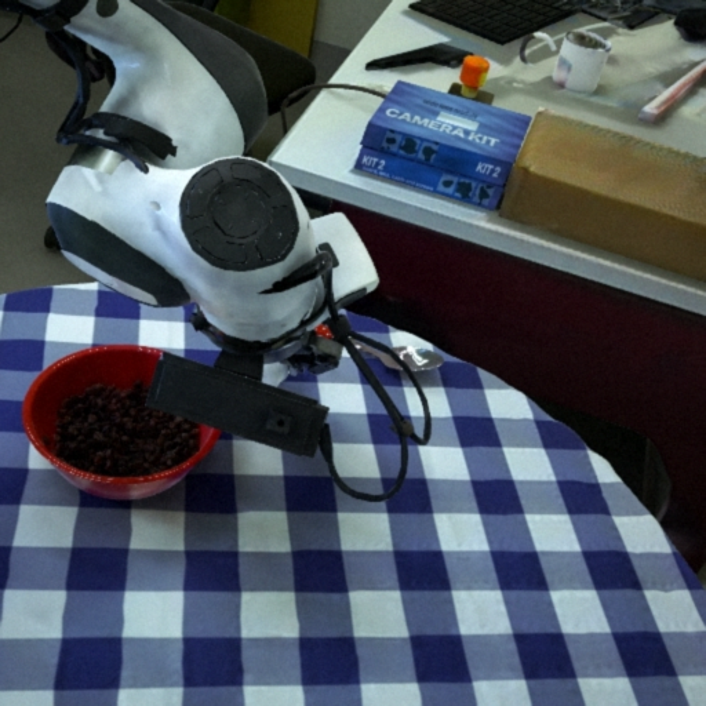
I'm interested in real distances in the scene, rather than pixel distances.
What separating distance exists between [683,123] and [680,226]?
0.470m

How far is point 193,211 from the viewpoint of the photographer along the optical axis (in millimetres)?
557

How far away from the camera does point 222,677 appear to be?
2.280 ft

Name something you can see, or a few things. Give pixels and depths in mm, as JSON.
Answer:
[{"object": "long brown carton", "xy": [559, 193], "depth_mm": 1212}, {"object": "blue carton", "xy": [446, 142], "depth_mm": 1240}, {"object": "mug", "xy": [578, 48], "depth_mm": 1551}, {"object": "red bowl", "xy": [104, 363], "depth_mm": 853}]

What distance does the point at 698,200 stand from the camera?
4.030 feet

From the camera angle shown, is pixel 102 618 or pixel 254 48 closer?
pixel 102 618

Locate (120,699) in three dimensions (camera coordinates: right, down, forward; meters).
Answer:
(-0.162, 0.241, 0.668)

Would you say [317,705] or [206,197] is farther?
[317,705]

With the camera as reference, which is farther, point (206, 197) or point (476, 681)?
point (476, 681)

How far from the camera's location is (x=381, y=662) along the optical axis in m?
0.728

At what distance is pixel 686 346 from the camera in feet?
4.101

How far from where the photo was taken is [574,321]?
50.17 inches

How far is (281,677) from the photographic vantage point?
0.704m

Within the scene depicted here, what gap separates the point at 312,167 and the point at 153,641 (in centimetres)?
72.3

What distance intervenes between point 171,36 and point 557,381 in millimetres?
866

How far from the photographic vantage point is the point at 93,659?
687 millimetres

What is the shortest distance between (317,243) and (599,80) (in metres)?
1.111

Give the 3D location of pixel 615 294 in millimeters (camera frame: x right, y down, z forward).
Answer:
(337, -75, 1233)
